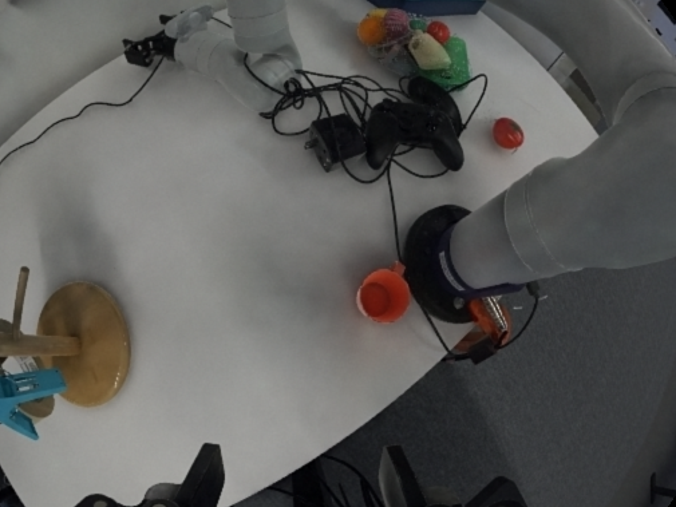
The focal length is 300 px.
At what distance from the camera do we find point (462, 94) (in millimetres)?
494

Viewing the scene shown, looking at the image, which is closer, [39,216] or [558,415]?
[39,216]

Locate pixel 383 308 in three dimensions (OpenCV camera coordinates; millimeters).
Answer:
(55, 66, 355)

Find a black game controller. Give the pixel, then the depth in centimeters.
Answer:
(412, 126), 37.5 centimeters

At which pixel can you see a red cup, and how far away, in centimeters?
(382, 290), 36.0 centimeters

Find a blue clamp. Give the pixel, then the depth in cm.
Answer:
(48, 381), 13.6 cm

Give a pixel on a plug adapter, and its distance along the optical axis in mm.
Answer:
(325, 138), 345 mm

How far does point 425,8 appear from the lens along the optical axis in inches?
20.52

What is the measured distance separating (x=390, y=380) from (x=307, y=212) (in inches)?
9.07

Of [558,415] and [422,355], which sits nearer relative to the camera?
[422,355]

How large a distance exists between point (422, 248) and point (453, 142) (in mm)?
164

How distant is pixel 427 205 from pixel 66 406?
1.888 feet

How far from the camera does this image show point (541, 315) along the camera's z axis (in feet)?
4.110

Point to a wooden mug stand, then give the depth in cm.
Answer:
[99, 332], 26.9 cm

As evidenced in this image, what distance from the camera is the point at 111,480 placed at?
0.228 metres

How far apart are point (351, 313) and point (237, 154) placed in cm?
25.6

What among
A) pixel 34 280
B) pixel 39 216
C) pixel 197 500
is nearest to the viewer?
pixel 197 500

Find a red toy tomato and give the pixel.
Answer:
(501, 133)

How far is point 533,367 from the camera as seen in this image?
1.175 meters

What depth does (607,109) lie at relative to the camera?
5.50 inches

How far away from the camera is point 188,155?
1.187 feet

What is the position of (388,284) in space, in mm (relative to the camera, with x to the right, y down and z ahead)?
(60, 36, 351)

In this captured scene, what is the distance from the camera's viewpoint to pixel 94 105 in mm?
356
